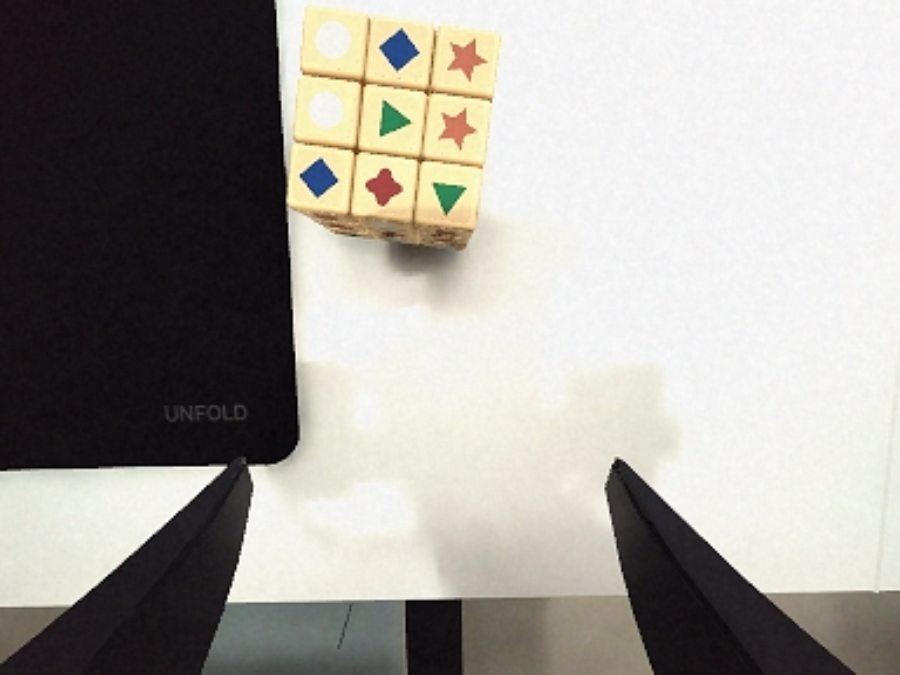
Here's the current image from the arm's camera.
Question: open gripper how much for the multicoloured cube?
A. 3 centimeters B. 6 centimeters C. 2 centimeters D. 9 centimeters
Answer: B. 6 centimeters

